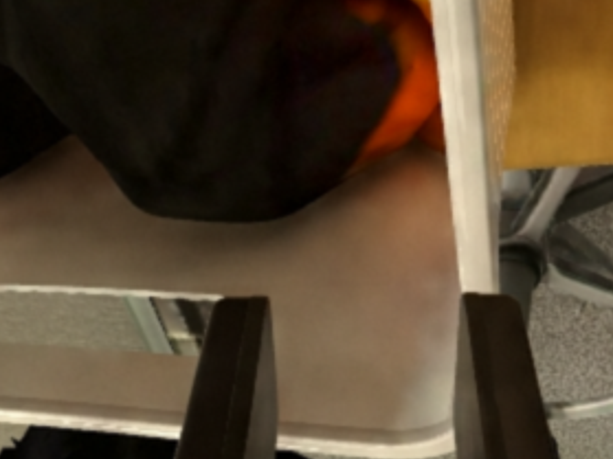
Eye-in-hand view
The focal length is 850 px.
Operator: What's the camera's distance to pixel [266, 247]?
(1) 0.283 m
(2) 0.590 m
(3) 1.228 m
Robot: (1)
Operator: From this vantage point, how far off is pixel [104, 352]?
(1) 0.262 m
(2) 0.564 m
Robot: (1)
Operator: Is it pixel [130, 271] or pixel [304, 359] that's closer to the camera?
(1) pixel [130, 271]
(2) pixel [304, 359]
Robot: (2)
